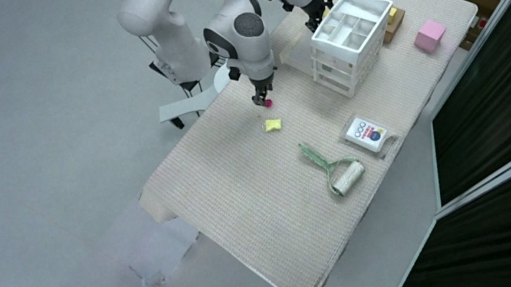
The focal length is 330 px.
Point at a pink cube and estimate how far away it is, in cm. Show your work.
Location: (431, 29)
Edges: (423, 48), (436, 22)
Size in the image = sqrt((436 - 423)**2 + (48 - 22)**2) = 29 px
Real size ~ 9.5 cm
Depth = focal length * real size / size in the image = 330 * 9.5 / 29 = 108.1 cm
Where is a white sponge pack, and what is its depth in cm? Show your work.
Location: (366, 132)
Edges: (346, 124), (384, 140)
Size in the image = sqrt((384 - 346)**2 + (140 - 124)**2) = 41 px
Real size ~ 12.7 cm
Depth = focal length * real size / size in the image = 330 * 12.7 / 41 = 102.2 cm
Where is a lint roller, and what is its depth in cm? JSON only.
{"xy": [340, 188], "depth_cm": 92.6}
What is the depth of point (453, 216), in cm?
129.6
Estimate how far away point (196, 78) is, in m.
1.173
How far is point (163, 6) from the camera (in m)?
0.891
